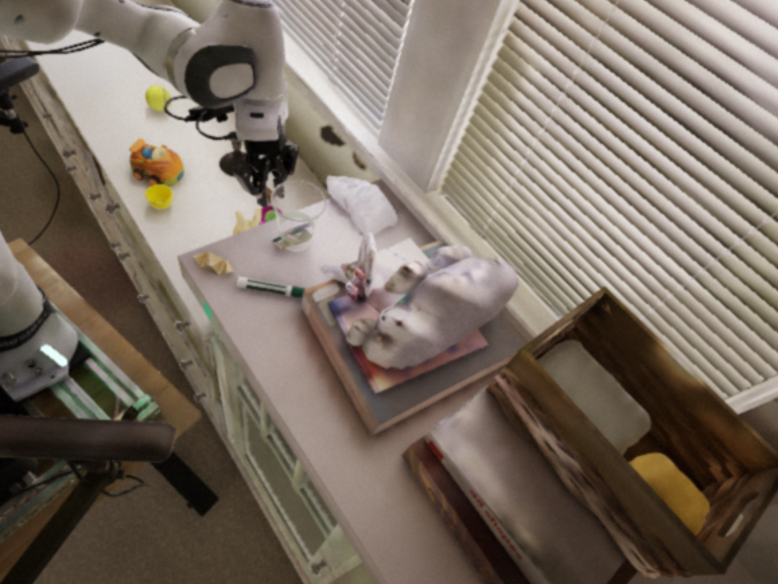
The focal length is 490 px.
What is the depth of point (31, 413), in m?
0.885
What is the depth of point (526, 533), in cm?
58.9
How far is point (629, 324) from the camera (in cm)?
64.9
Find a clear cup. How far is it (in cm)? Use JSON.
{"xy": [296, 225], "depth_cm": 81.1}
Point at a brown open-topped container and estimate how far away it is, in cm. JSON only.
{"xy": [557, 433], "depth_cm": 60.0}
